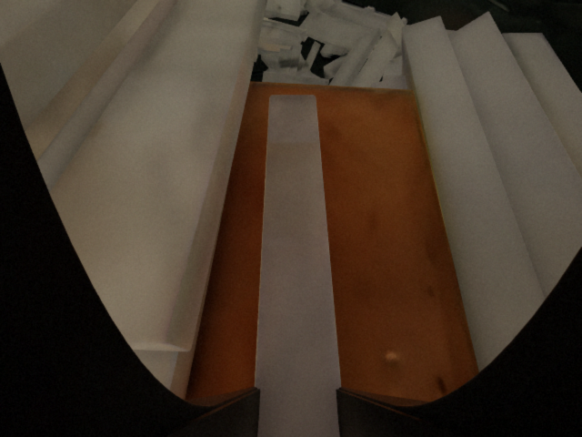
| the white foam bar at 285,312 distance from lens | 4 inches |
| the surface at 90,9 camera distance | 7 inches |
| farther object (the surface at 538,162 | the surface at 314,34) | the surface at 314,34 |
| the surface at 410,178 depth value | 9 inches |
